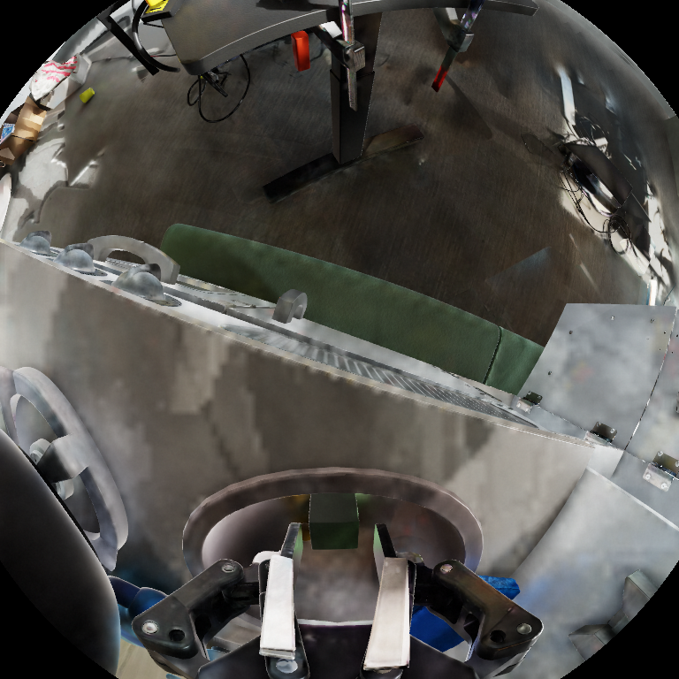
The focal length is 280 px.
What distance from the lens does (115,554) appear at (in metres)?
0.087

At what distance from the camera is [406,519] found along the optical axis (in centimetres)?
15.6

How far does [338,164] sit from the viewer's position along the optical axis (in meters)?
0.772

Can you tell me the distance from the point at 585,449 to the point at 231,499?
0.606 ft

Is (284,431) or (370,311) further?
(370,311)

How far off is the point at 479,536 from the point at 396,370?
0.121 m

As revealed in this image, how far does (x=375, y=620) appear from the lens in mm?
54

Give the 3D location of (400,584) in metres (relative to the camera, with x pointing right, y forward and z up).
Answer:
(0.022, 0.073, -0.090)

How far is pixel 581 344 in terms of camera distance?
0.398 m

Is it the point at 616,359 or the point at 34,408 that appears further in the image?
the point at 616,359

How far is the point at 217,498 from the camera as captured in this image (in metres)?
0.097

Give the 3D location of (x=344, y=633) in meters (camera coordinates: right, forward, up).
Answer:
(0.002, 0.055, -0.097)

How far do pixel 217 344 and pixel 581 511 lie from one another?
0.682 ft

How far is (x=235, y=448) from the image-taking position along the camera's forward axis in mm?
97

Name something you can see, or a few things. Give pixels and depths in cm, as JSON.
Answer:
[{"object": "green cube", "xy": [326, 525], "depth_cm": 13.6}]

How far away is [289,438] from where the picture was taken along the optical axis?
3.82 inches

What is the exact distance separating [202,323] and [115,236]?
0.203m
